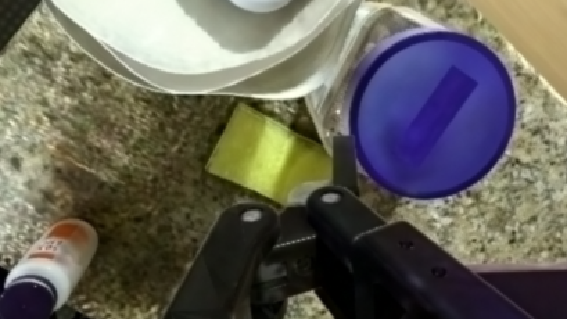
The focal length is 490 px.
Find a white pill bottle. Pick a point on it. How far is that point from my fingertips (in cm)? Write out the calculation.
Where the fingertips would meet: at (457, 147), depth ≈ 16.8 cm
White pill bottle: at (42, 265), depth ≈ 38.9 cm
Ahead = object depth - fingertip depth = 38.9 - 16.8 = 22.1 cm
Right of the fingertips ≈ -27.6 cm
Down from the fingertips ≈ 11.1 cm
Total distance = √(ahead² + right² + down²) = √(22.1² + (-27.6)² + 11.1²) = 37.1 cm
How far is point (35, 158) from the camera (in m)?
0.450
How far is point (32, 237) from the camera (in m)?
0.467
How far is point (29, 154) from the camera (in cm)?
44.9
